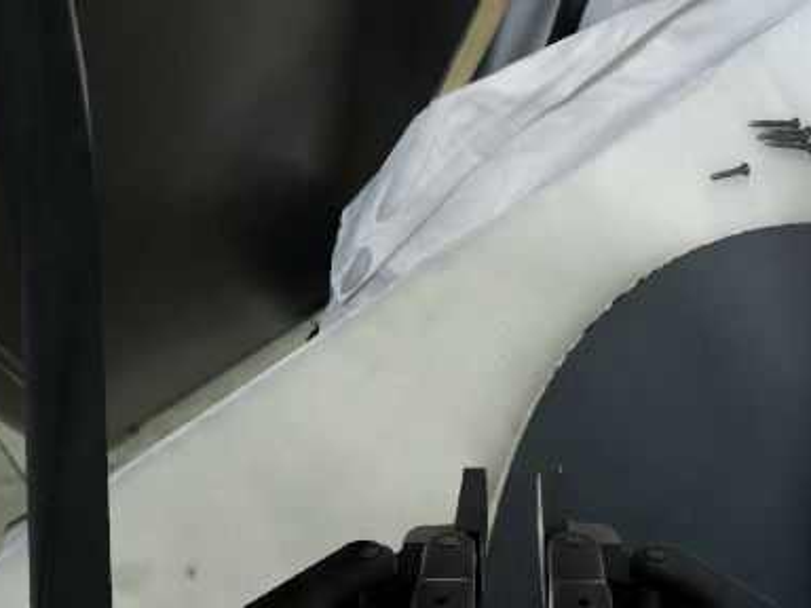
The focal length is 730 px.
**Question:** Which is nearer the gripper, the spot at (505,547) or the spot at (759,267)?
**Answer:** The spot at (505,547)

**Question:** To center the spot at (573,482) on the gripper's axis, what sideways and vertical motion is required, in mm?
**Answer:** 26 mm to the right; 34 mm down

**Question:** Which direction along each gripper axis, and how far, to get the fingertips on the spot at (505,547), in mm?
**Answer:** 2 mm to the left; 51 mm down; 60 mm forward

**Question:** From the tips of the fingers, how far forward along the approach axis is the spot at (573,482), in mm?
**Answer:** 81 mm

